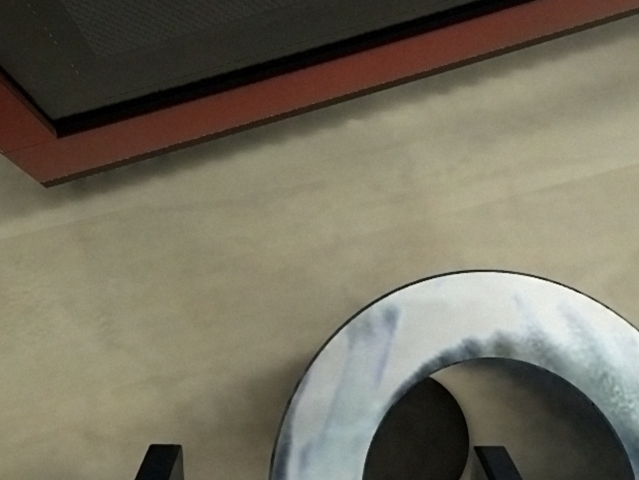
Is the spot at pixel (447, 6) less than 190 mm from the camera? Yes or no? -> no
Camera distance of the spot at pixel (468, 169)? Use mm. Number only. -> 321
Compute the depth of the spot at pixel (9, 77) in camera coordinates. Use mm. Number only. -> 208
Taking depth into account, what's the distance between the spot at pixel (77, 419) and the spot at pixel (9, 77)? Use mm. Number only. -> 160
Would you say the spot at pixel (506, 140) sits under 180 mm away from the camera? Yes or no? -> no
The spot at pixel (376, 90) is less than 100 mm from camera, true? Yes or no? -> no
